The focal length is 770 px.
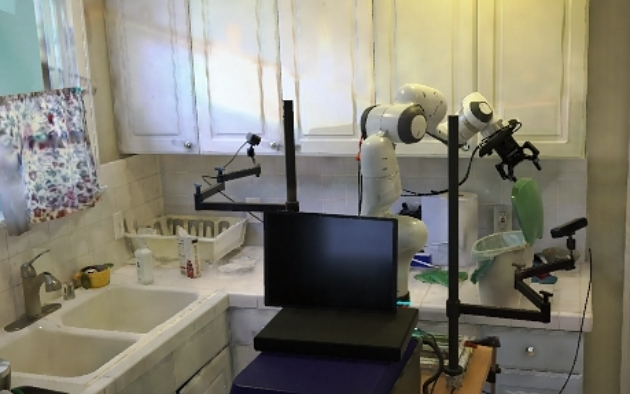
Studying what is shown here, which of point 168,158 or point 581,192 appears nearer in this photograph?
point 581,192

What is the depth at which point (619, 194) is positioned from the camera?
3.00 m

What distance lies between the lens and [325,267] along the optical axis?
206.8 cm

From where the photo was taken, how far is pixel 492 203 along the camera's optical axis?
317.0cm

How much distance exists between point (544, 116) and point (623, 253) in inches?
28.87

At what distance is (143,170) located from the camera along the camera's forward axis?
11.537ft

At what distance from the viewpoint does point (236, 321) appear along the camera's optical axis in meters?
2.96

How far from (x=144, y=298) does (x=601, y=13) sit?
2081 millimetres

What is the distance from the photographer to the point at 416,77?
2849mm

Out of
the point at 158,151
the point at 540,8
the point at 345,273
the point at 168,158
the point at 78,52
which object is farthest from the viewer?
the point at 168,158

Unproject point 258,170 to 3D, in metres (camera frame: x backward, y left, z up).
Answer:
(-2.701, 0.197, 0.091)

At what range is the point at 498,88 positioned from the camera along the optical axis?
9.042ft

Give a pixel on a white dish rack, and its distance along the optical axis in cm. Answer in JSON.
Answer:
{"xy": [231, 239], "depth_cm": 343.0}

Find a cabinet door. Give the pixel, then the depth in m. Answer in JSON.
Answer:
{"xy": [135, 35], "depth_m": 3.196}

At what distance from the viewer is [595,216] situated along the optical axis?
9.997 ft

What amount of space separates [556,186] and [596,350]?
2.347ft

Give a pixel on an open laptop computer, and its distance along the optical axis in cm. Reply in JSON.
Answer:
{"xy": [328, 277], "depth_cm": 206.9}

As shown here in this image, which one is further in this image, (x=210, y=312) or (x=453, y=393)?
(x=210, y=312)

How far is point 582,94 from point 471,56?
412mm

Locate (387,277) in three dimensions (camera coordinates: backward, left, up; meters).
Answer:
(-2.022, -0.192, -0.213)
